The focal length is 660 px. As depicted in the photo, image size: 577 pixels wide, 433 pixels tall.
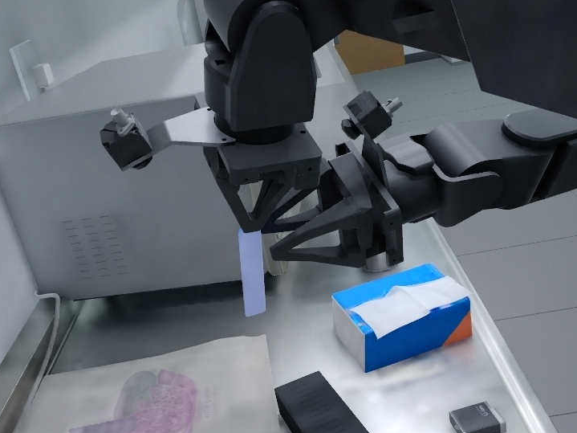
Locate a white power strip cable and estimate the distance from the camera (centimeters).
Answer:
[27, 406], 76.1 centimeters

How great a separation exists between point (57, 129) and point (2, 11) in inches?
11.41

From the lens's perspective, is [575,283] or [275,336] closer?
[275,336]

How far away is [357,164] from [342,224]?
0.061 metres

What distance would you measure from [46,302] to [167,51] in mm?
517

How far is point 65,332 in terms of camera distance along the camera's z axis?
3.037ft

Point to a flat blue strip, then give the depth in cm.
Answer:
[252, 286], 57.4 cm

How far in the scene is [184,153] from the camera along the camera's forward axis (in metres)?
0.843

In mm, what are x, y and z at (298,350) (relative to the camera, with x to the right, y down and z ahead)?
(12, 162, 793)

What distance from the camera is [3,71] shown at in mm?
969

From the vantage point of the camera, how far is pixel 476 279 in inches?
92.97

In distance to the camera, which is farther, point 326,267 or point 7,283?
point 326,267

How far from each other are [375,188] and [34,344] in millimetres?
538

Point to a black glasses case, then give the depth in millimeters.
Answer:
(313, 403), 650 millimeters

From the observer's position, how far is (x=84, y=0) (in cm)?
143.8

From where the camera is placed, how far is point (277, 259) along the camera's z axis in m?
0.539

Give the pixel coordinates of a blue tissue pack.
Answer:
(408, 312)

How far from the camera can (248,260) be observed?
0.549 meters

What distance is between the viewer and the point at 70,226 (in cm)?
90.2

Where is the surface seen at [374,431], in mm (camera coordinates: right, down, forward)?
(85, 212, 648)
